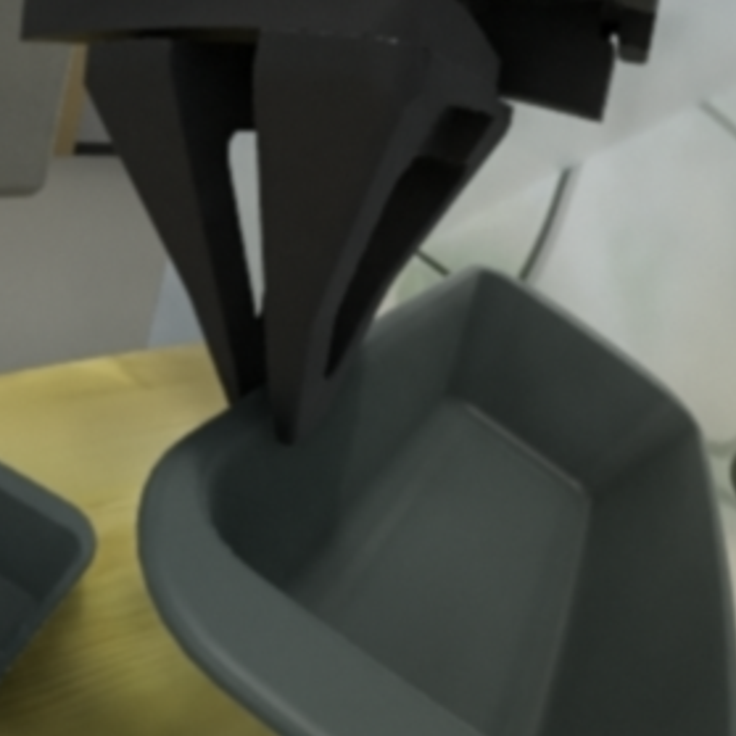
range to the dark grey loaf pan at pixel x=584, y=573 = 21.3 centimeters
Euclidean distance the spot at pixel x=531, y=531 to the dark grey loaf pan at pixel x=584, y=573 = 2.6 centimeters
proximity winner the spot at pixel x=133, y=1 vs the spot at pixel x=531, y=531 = the spot at pixel x=133, y=1
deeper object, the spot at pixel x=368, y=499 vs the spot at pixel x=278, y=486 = the spot at pixel x=368, y=499
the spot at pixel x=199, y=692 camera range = 30.4 centimeters
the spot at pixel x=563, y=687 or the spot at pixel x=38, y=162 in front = the spot at pixel x=563, y=687
